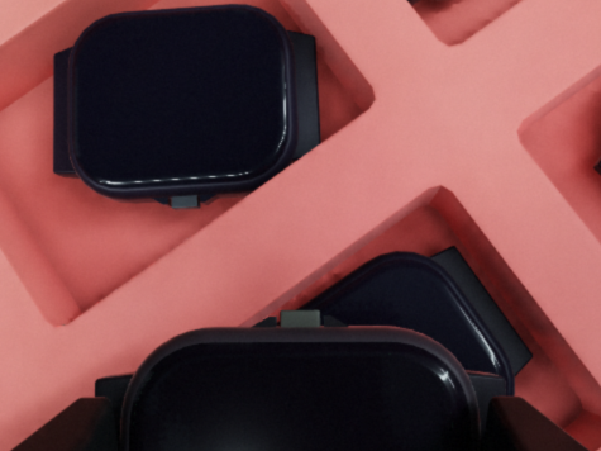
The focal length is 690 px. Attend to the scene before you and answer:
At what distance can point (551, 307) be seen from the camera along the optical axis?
5.30 inches

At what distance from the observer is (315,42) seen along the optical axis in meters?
0.160

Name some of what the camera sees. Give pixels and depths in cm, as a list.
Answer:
- black watch (182, 70): 15.4 cm

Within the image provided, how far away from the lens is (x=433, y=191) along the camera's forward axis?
14.4 centimetres

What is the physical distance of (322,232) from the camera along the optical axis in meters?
0.140

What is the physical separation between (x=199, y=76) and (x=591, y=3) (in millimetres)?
84

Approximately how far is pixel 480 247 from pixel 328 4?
0.060 meters

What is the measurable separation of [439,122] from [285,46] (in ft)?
0.128

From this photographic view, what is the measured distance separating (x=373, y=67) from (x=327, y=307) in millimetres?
51

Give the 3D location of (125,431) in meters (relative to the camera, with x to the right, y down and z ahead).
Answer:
(-0.025, 0.029, 0.098)

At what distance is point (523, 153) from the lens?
0.139 metres

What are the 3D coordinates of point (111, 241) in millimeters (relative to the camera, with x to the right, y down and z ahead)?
(-45, 4, 165)

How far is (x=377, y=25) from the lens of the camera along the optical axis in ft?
0.474

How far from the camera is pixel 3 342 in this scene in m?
0.141

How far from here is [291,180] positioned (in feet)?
0.464
